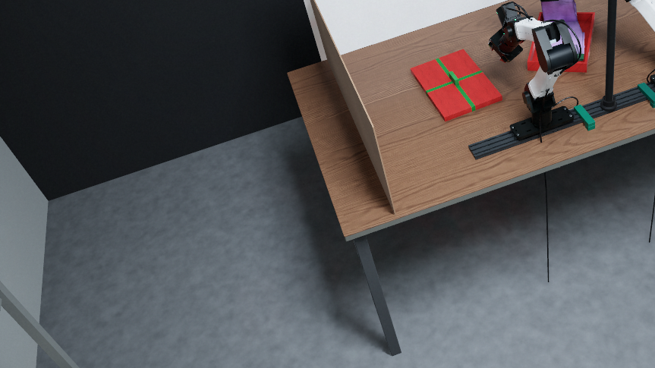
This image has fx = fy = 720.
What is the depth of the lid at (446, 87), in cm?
257.8
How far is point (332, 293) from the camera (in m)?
2.970
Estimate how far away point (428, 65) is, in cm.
267.3
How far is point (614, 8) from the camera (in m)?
2.086
